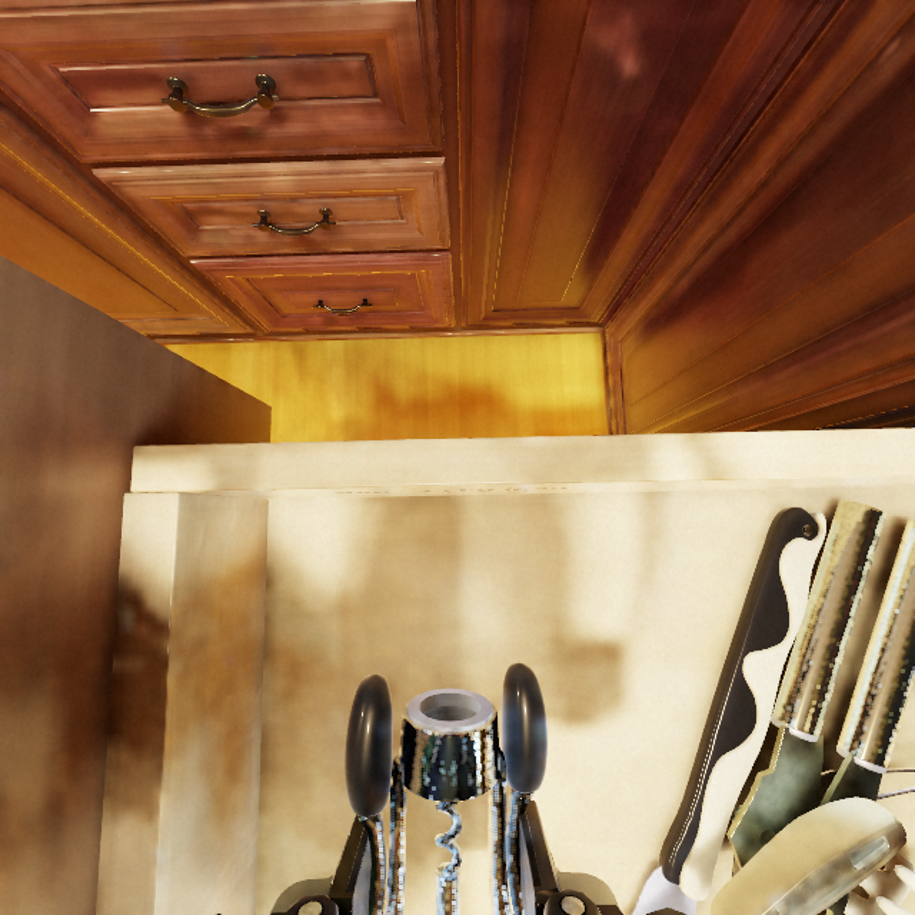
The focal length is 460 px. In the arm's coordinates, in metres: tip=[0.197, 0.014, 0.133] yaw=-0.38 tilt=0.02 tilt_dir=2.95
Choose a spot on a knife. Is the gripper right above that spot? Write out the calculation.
Knife: pixel (704, 805)
Going straight down, the gripper lands at: (454, 741)
Gap right in the picture: about 0.102 m
Gap up in the picture: about -0.018 m
Picture right, in the arm's axes = (cos(yaw), sin(yaw)) = (cos(-0.38), sin(-0.38)) = (0.929, -0.371)
Picture up, in the arm's axes = (-sin(yaw), cos(yaw)) = (0.371, 0.929)
Move = gap right * picture right + gap up * picture up = 0.102 * (0.929, -0.371) + (-0.018) * (0.371, 0.929) = (0.088, -0.055) m
Goal = tip + move = (0.197, 0.014) + (0.088, -0.055) = (0.285, -0.041) m
Length of the move = sqrt(0.088^2 + (-0.055)^2) = 0.104 m
Lined up (within 0.02 m)? 0.104 >= 0.02, so no
